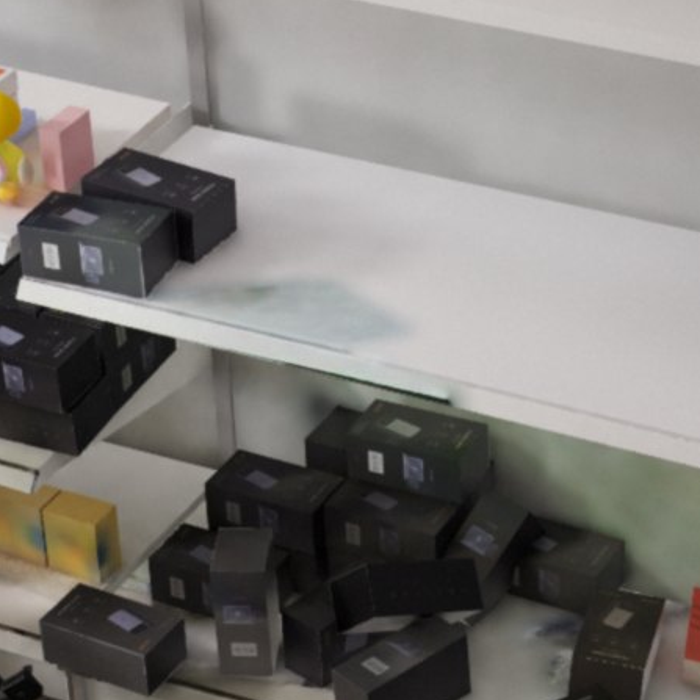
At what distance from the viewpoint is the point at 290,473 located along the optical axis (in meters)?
4.208

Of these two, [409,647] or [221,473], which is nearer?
[409,647]

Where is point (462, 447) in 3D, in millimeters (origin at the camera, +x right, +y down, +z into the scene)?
(159, 137, 4093)

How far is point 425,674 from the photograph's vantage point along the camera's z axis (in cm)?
391.6

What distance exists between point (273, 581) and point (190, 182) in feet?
1.968

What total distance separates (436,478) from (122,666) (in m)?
0.514

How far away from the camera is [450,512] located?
4.106 m

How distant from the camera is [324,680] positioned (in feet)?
13.172

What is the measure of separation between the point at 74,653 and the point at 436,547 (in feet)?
1.735

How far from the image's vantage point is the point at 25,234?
12.306 feet

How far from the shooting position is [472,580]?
400.5 centimetres

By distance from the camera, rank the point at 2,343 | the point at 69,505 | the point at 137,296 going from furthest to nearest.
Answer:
the point at 69,505 → the point at 2,343 → the point at 137,296

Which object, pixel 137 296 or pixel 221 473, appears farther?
pixel 221 473

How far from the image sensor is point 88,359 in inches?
156.83

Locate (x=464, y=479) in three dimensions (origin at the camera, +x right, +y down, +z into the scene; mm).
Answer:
(162, 184, 4097)

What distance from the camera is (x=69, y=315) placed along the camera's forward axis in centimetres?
402.2

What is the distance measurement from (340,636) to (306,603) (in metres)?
0.067
